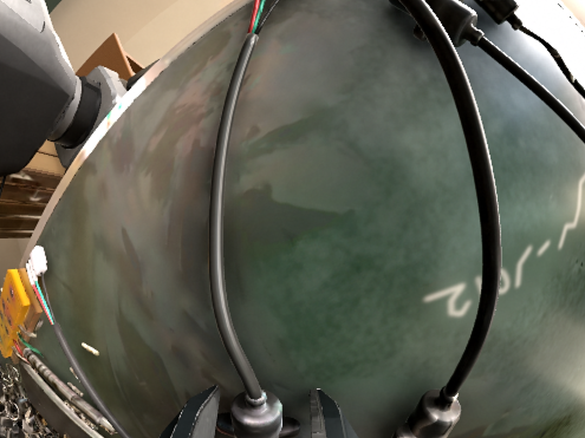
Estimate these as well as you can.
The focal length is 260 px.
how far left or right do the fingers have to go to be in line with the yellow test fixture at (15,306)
22.4 centimeters to the left.

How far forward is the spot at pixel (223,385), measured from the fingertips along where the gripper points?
0.7 centimeters.

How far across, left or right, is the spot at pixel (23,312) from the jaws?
22.0 centimeters to the left.

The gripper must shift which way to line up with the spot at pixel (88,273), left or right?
Left.

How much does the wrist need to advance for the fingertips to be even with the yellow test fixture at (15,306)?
1.7 centimeters.

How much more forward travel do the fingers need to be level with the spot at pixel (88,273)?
3.0 centimeters.

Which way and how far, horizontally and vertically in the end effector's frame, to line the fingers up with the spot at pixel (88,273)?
12.0 centimeters to the left and 4.5 centimeters up.

